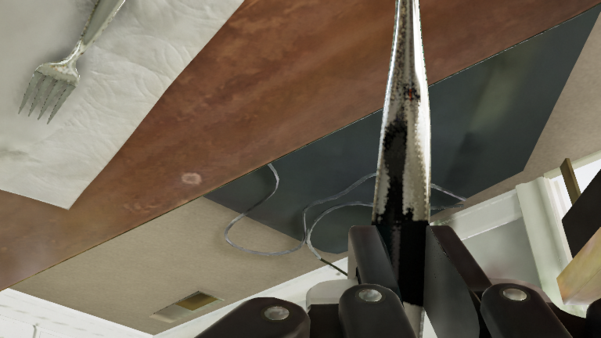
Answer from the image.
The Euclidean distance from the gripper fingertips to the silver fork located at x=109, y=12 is 233mm.
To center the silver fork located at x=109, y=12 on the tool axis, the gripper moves 115mm left and 51mm up.
